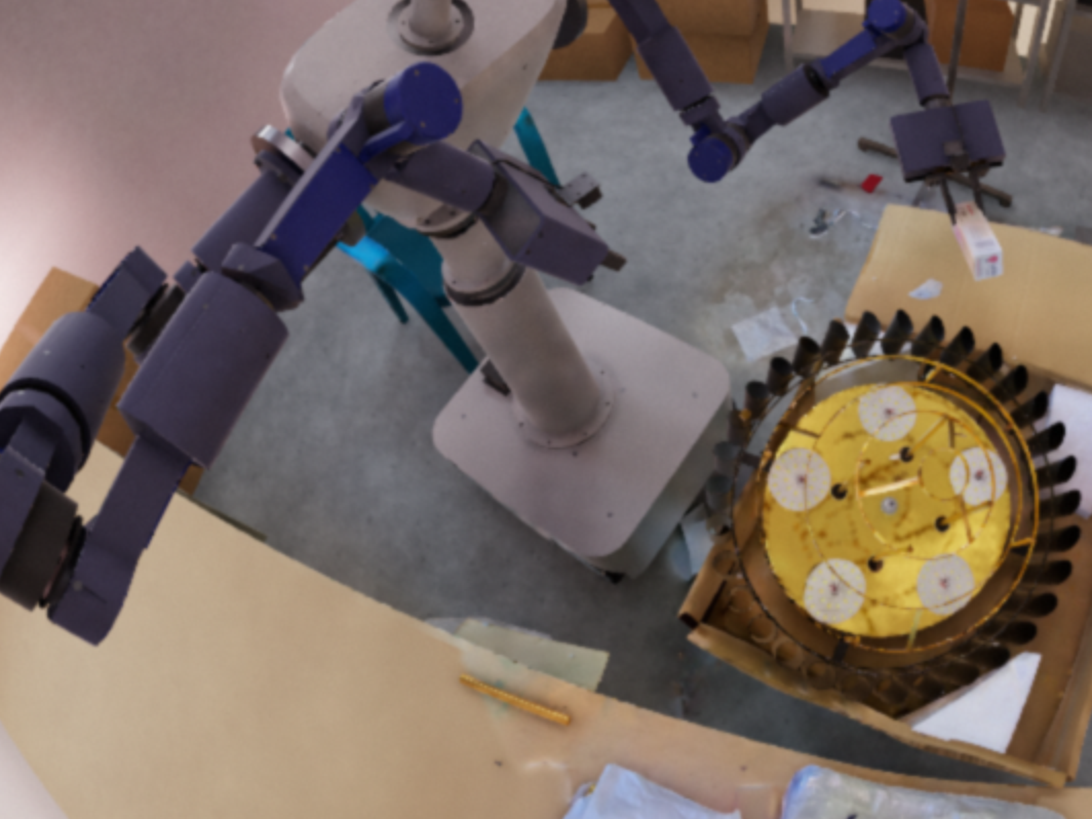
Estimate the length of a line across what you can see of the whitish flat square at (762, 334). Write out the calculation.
True size: about 15.1 cm
Edges: (740, 344), (786, 324)
Apparent size = sqrt((786 - 740)^2 + (344 - 324)^2) = 50 px
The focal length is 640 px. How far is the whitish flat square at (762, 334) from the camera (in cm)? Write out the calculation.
Depth = focal length * true size / apparent size = 640 * 15.1 / 50 = 193.3 cm
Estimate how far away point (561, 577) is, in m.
1.595
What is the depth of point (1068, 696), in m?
0.592
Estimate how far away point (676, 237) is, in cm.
210.8
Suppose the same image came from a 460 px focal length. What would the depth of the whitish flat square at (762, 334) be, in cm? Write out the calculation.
Depth = focal length * true size / apparent size = 460 * 15.1 / 50 = 138.9 cm
